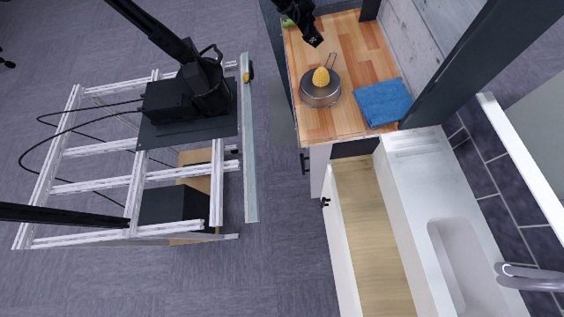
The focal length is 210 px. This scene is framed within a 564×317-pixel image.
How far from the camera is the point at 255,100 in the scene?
125.9 centimetres

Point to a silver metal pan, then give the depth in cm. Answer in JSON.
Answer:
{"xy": [333, 91], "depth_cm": 44.8}

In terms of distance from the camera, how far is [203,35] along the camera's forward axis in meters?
1.560

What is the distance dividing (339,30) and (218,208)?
54.9 cm

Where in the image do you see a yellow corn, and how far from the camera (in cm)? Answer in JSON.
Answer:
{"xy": [322, 74], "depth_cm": 43.0}

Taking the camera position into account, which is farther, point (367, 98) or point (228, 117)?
point (228, 117)

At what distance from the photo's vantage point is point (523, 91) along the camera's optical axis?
105.1cm

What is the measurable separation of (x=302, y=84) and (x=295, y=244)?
71.8 centimetres

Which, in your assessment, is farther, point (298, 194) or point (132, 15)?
point (298, 194)

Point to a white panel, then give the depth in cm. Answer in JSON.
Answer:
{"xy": [346, 263], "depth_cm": 44.9}

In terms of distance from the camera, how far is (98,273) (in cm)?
99.3

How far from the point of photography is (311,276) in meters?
0.867

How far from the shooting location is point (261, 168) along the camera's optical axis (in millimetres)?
1084

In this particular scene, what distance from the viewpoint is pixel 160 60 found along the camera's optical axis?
1518mm

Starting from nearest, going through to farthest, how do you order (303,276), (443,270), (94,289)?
(443,270), (303,276), (94,289)

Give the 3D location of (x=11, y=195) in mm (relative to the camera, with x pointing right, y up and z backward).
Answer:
(-1630, -221, -1238)

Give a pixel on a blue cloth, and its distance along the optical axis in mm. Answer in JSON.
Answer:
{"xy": [388, 108], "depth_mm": 439}

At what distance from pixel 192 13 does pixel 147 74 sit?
66.0cm

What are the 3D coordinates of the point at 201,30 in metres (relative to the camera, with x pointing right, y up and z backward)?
(-0.623, 0.991, -1.586)

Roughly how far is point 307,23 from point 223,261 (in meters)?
0.965

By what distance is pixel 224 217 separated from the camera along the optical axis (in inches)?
39.85
